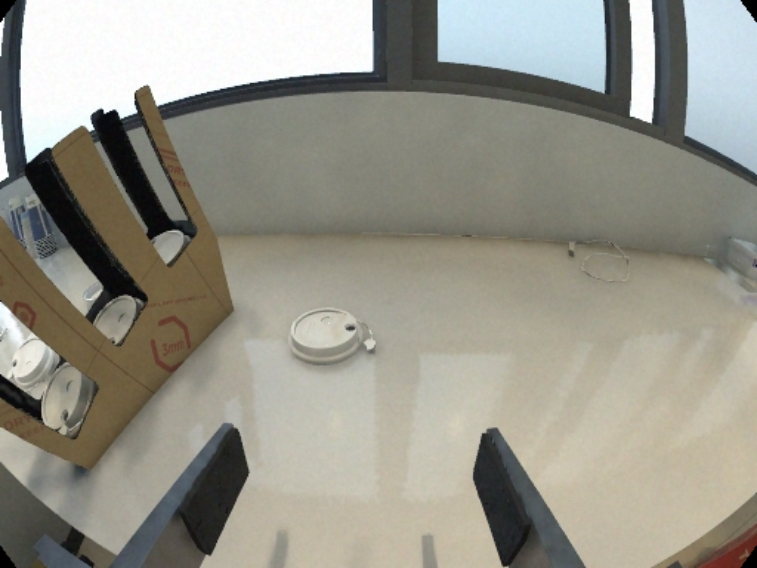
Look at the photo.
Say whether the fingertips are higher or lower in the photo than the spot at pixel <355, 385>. Lower.
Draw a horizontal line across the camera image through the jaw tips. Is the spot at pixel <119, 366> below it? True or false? False.
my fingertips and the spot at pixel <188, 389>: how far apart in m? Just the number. 0.271
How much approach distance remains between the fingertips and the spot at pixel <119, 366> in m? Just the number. 0.117
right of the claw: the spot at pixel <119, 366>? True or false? False.
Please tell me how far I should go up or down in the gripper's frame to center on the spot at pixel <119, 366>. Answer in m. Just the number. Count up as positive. -0.037
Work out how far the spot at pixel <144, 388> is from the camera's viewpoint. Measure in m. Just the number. 0.256
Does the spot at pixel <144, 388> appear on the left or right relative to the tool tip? left
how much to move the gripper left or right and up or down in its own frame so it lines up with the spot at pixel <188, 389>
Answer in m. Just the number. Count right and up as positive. (-0.196, -0.083)
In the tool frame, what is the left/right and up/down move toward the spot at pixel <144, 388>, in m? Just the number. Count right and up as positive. (-0.238, -0.073)
